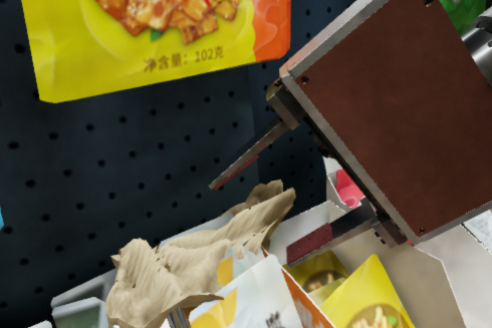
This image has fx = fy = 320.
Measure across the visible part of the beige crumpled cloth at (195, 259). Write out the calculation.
Physical size ≈ 14.9 cm
Edge pixels: (105, 309), (293, 206)
Size in the image = √((293 - 105)² + (309 - 206)²) = 214 px
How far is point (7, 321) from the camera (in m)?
0.250
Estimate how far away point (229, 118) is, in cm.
29.7
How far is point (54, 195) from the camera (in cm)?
24.0
